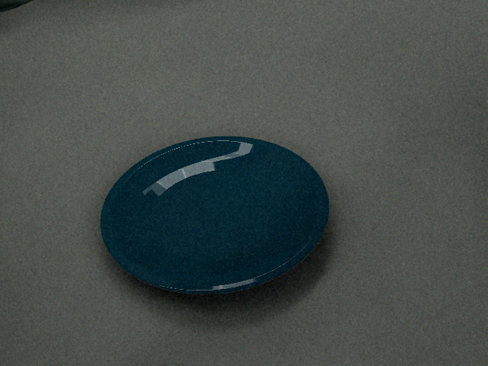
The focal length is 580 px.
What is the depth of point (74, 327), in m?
0.222
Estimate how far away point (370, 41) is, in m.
0.387
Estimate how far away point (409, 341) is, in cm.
21.8
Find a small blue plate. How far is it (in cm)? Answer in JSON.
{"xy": [161, 216], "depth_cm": 26.0}
